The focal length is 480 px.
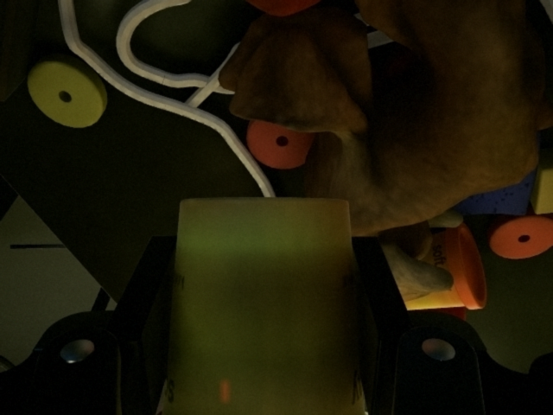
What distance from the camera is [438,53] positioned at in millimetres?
167

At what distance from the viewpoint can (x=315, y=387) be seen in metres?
0.091

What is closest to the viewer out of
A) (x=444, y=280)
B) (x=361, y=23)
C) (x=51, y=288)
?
(x=361, y=23)

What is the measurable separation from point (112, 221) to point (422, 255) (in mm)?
202

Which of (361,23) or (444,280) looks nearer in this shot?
(361,23)

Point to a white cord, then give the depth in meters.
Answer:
[109,74], 0.227 meters

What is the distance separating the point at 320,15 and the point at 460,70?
0.062m

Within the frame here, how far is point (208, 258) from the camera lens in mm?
93

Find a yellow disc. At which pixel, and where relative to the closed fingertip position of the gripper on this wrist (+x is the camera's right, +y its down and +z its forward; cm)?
(73, 94), offset (-10.0, -7.3, 12.1)

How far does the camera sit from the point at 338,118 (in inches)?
7.34

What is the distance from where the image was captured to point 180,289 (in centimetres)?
9.9

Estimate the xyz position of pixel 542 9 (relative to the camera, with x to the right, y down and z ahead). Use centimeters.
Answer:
(11.2, -8.3, 20.1)

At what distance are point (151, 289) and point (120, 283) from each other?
30.3 cm

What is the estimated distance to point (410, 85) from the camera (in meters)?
0.205

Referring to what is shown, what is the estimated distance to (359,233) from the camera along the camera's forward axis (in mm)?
202

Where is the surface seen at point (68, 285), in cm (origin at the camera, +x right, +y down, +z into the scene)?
(-75.3, 28.4, 173.2)

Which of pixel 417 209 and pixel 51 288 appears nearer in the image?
pixel 417 209

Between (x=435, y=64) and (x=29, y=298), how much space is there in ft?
6.462

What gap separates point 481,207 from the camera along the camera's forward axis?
26.3cm
